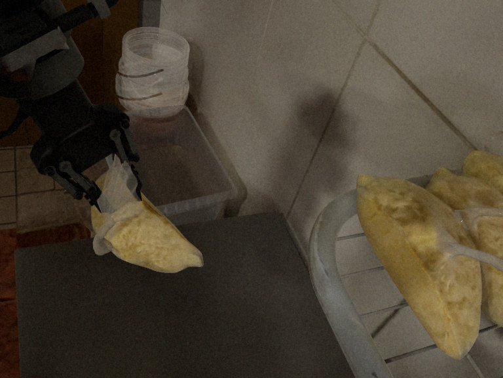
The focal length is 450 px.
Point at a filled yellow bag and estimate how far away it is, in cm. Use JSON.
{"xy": [116, 232], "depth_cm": 46.7}
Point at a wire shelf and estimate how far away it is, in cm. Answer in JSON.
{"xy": [370, 365], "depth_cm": 28.5}
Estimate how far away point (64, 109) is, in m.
0.363
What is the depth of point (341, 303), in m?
0.311
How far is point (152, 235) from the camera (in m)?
0.467
